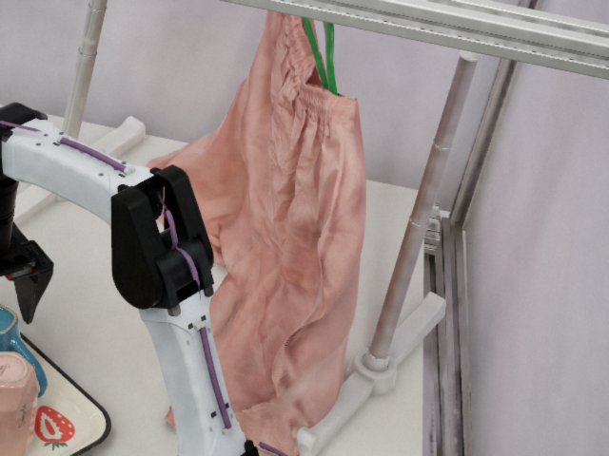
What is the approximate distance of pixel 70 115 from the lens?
2595mm

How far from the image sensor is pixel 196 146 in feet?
8.876

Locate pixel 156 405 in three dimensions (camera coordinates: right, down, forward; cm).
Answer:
(-17.9, 21.5, 241.4)

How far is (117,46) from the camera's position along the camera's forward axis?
2.769 metres

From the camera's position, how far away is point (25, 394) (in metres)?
2.239

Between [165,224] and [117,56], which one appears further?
[117,56]

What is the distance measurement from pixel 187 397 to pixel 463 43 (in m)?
0.757

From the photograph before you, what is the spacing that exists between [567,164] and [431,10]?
891 mm

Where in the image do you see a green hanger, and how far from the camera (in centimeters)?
(326, 83), 229.3 centimeters

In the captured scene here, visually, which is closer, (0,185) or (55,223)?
(0,185)

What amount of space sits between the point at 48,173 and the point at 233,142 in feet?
1.778

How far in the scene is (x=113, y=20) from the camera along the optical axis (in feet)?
8.997

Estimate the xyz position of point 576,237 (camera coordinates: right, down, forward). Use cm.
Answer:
(30.0, 1.1, 220.5)

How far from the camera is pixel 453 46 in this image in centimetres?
147.4

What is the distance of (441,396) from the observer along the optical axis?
2.591m

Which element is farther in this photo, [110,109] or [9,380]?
[110,109]

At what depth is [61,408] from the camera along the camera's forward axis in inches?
93.35

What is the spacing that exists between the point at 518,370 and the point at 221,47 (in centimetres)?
68.2
